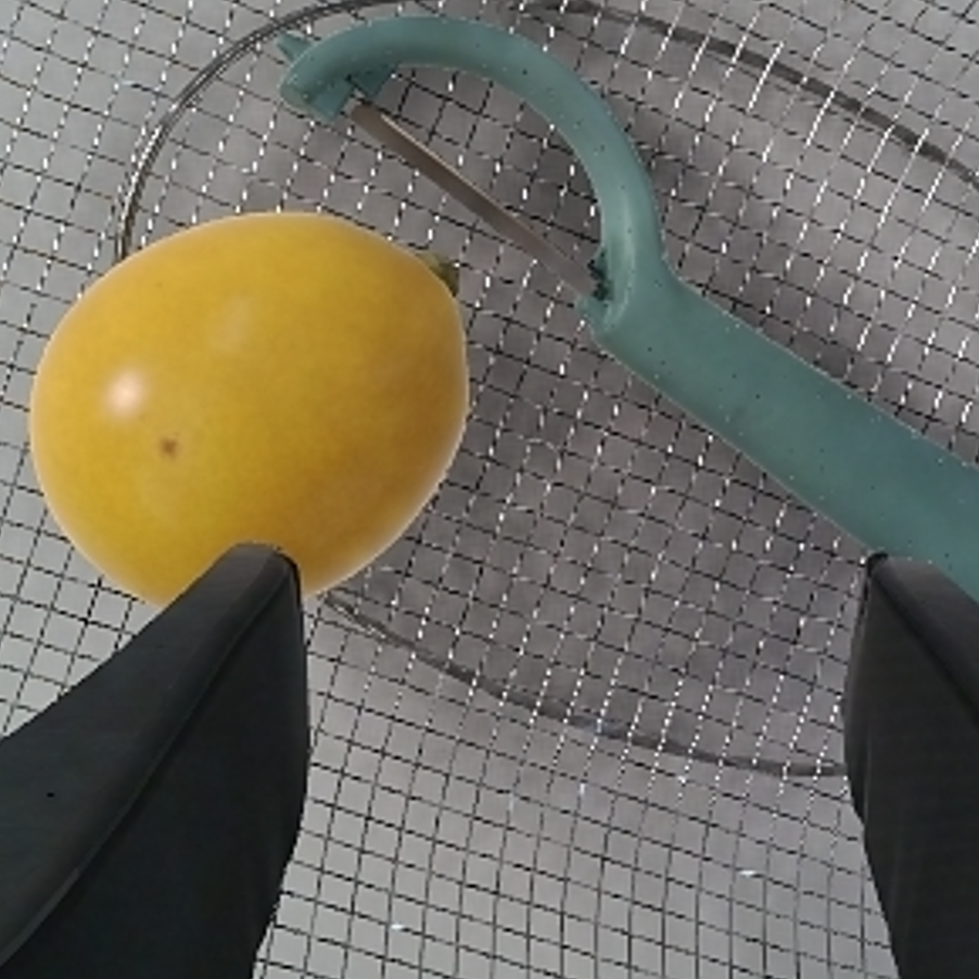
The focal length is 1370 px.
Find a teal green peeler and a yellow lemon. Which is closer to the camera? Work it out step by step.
Teal green peeler: pixel (717, 362), depth: about 23.0 cm
Yellow lemon: pixel (261, 359), depth: about 18.2 cm
Depths: 18.2 < 23.0
Closer: yellow lemon
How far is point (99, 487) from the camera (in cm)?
18.2
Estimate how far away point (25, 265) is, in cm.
24.1
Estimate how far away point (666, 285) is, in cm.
22.8
